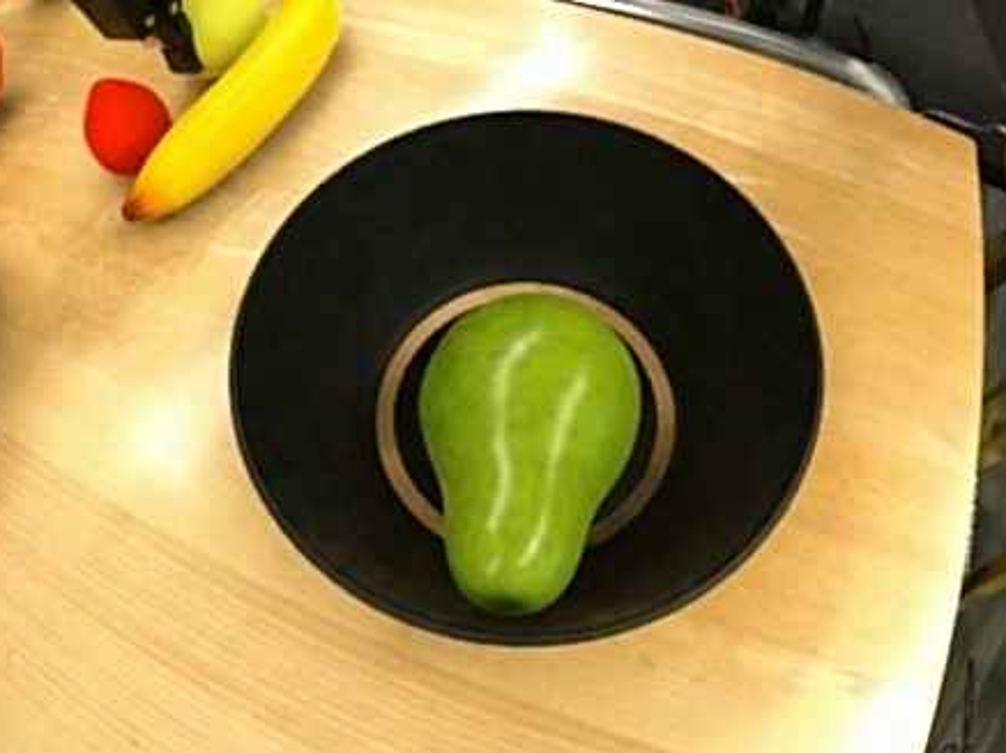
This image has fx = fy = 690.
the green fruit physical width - 5.7 cm.
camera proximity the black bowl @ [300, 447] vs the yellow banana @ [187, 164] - The black bowl.
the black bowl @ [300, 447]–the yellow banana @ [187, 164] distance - 14.9 cm.
